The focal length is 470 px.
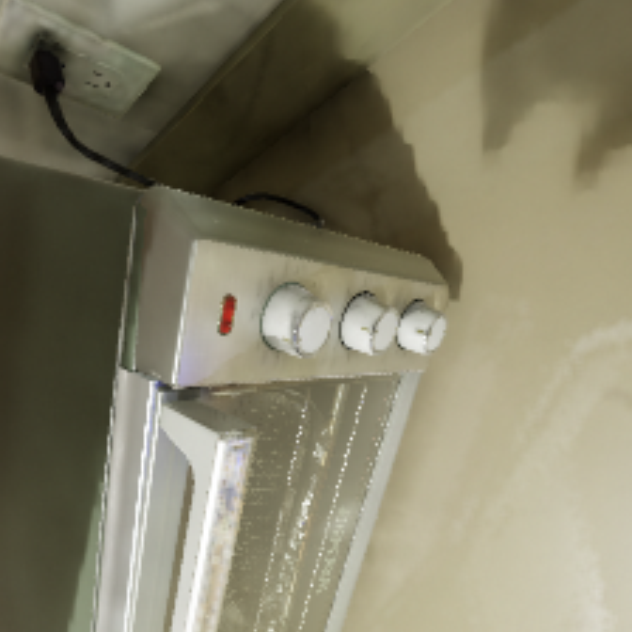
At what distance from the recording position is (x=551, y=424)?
1.188 ft

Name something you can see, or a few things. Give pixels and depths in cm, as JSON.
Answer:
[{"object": "silver mini oven", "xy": [111, 450], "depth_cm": 25.0}]

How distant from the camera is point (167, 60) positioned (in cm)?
44.5

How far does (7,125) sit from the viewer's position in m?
0.465

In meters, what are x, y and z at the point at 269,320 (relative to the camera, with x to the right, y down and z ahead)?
(-0.024, 0.012, 0.253)

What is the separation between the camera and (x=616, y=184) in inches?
14.04

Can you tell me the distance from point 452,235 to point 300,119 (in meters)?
0.216

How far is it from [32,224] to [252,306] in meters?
0.156

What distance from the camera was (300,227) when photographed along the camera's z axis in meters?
0.291

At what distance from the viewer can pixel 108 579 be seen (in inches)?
9.81

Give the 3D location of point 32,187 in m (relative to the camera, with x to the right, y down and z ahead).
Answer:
(-0.167, -0.063, 0.304)

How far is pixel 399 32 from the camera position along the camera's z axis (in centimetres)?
46.6

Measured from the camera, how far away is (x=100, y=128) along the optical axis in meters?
0.497
